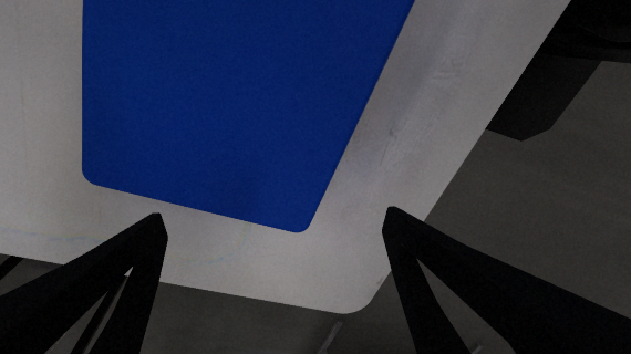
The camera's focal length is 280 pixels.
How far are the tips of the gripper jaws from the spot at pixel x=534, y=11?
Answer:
31.6 cm.
